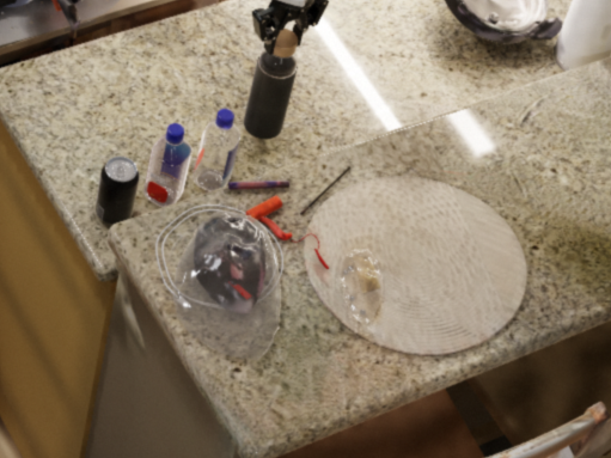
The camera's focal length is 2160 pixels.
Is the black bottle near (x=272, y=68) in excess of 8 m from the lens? Nope.
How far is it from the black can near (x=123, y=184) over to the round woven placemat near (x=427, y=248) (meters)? About 0.53 m.
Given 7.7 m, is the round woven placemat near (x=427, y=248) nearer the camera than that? Yep.
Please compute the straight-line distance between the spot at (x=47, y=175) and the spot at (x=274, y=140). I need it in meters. About 0.43 m.
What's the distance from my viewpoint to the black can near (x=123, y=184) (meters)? About 3.68 m.
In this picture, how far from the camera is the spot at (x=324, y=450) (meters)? About 3.83 m.
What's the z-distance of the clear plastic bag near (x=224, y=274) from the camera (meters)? About 3.55 m.
